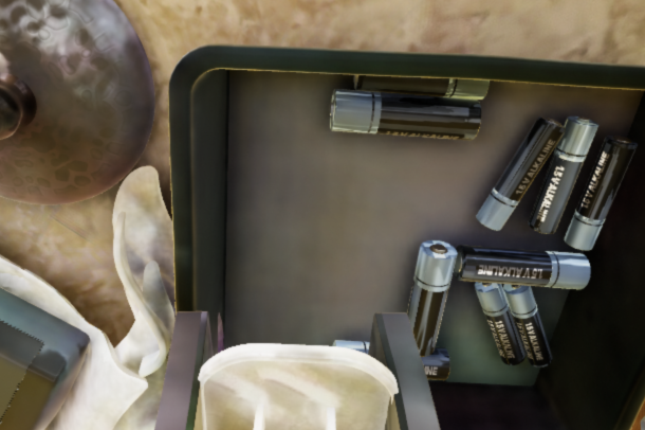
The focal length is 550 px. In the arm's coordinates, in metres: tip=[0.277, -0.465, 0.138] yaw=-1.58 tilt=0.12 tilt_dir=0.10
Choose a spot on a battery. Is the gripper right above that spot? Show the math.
Battery: at (512, 262)
Going straight down, the gripper lands at: (287, 166)
Gap right in the image ≈ 0.086 m
Gap up in the image ≈ -0.034 m
Image right, in the arm's axes = (cos(yaw), sin(yaw)) = (cos(-1.58), sin(-1.58)) = (-0.009, -1.000)
Image up, in the arm's axes = (-sin(yaw), cos(yaw)) = (1.000, -0.009)
Move = gap right × image right + gap up × image up = 0.086 × (-0.009, -1.000) + (-0.034) × (1.000, -0.009) = (-0.035, -0.086) m
Target = tip + move = (0.277, -0.465) + (-0.035, -0.086) = (0.242, -0.551) m
Distance to move = √((-0.035)² + (-0.086)²) = 0.093 m
Lined up (within 0.02 m)? 0.093 ≥ 0.02, so no
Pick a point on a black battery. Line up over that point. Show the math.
Black battery: at (431, 273)
Going straight down, the gripper lands at: (287, 166)
Gap right in the image ≈ 0.055 m
Gap up in the image ≈ -0.038 m
Image right, in the arm's axes = (cos(yaw), sin(yaw)) = (cos(-1.58), sin(-1.58)) = (-0.009, -1.000)
Image up, in the arm's axes = (-sin(yaw), cos(yaw)) = (1.000, -0.009)
Move = gap right × image right + gap up × image up = 0.055 × (-0.009, -1.000) + (-0.038) × (1.000, -0.009) = (-0.038, -0.055) m
Target = tip + move = (0.277, -0.465) + (-0.038, -0.055) = (0.239, -0.520) m
Distance to move = √((-0.038)² + (-0.055)²) = 0.067 m
Lined up already (within 0.02 m)? 0.067 ≥ 0.02, so no
